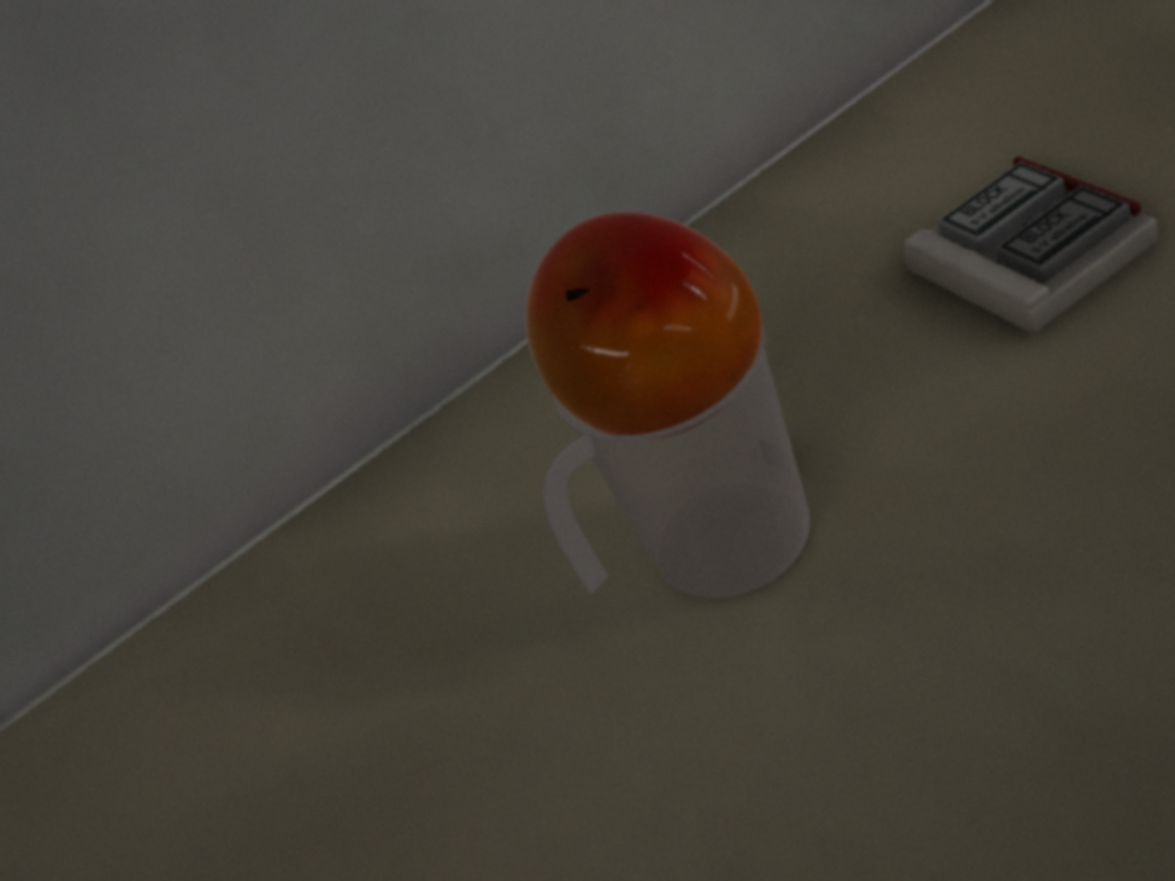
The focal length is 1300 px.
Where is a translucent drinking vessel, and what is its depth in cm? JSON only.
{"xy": [720, 470], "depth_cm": 44.3}
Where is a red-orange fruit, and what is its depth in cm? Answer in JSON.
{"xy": [652, 312], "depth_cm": 40.8}
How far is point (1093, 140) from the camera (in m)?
0.61
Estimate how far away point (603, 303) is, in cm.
41.1
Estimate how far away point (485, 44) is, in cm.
59.7
